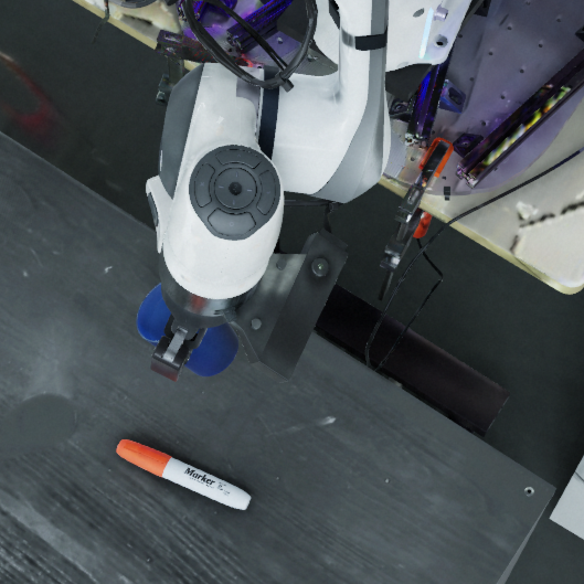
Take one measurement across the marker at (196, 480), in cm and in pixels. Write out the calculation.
Real size ≈ 8.6 cm
Edge pixels: (165, 466), (248, 503)
Size in the image = √((248 - 165)² + (503 - 466)²) = 91 px
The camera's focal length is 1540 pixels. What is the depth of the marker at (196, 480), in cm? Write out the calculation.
Distance = focal length · real size / size in the image = 1540 · 8.6 / 91 = 145.5 cm
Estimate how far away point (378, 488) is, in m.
1.472
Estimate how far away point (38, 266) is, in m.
1.572
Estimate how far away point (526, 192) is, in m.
1.644
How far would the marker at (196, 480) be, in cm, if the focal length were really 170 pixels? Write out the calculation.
Distance = focal length · real size / size in the image = 170 · 8.6 / 91 = 16.1 cm
